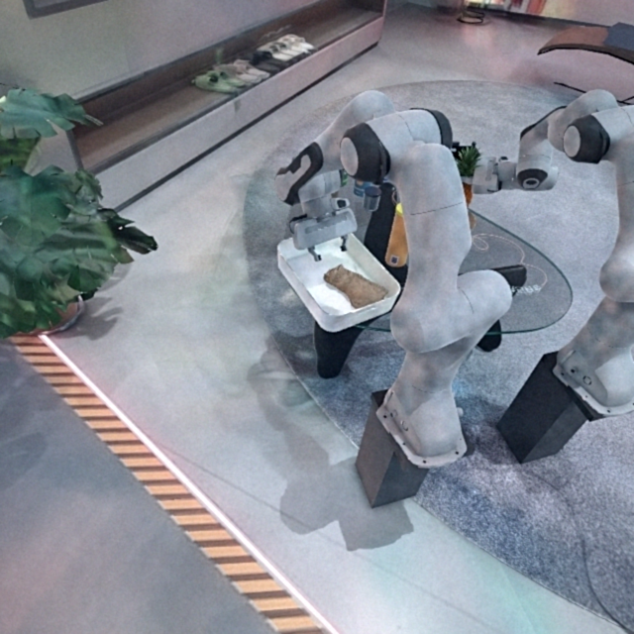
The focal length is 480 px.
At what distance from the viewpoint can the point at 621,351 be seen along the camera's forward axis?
3.719 ft

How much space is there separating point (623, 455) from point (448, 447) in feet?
2.882

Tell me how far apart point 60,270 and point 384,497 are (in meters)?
1.003

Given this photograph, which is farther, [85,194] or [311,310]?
[85,194]

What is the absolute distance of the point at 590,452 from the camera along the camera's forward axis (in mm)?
1535

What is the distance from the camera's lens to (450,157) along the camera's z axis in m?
0.797

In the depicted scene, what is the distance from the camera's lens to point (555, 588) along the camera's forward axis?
124.8 centimetres

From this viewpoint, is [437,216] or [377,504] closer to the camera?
[437,216]

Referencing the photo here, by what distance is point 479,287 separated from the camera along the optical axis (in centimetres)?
86.6

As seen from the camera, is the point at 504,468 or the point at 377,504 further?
the point at 504,468

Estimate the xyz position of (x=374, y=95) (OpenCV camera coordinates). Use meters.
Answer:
(0.111, -0.423, 0.909)

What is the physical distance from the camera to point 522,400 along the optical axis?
4.662ft

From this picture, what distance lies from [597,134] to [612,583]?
45.00 inches

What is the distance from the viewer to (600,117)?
1.038m

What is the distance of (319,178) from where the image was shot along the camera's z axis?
1.207 m

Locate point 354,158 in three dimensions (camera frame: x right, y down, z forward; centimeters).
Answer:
(6.5, -28.0, 83.9)

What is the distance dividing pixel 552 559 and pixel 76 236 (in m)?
1.476
